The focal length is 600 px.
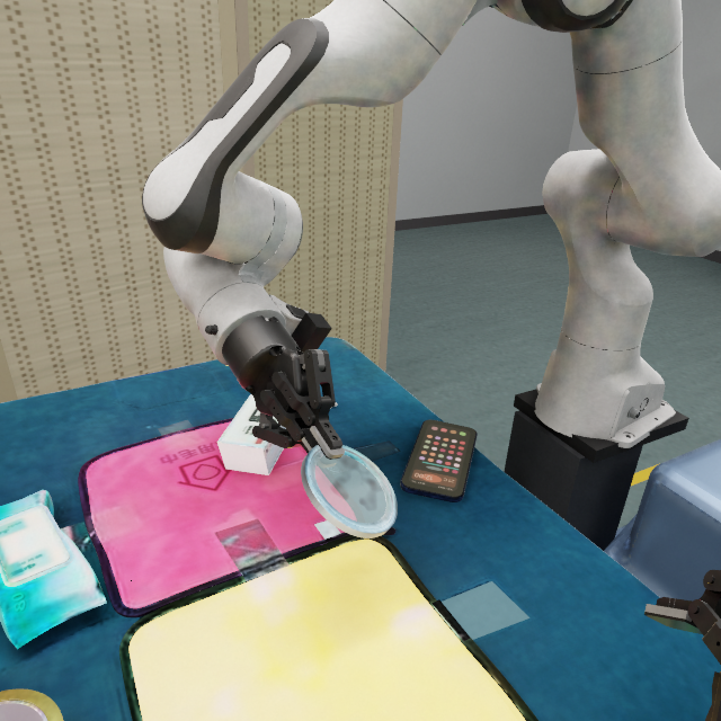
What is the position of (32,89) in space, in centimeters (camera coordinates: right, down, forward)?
(-63.6, -52.5, 116.4)

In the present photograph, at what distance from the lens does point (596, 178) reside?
2.524ft

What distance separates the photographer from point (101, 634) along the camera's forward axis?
0.58m

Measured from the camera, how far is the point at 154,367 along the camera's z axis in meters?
1.57

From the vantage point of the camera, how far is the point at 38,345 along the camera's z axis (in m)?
1.35

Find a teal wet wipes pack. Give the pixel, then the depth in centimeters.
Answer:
(46,571), 59.0 centimeters

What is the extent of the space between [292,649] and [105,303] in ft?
3.58

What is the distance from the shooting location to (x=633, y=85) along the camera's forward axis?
0.63 m

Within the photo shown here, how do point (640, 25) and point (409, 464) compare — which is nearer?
point (640, 25)

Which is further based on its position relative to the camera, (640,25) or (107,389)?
(107,389)

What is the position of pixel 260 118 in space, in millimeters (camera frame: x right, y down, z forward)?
(-92, -222, 552)

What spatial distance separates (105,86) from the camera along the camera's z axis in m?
1.25

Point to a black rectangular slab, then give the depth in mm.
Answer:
[445, 470], 809 mm

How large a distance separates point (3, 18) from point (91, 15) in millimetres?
162

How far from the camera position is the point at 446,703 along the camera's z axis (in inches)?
20.68

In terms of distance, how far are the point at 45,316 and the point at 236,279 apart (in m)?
0.88

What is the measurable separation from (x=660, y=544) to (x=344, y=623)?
47.9cm

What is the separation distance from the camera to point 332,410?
0.95 meters

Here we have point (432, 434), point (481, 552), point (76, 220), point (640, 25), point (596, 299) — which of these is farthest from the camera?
point (76, 220)
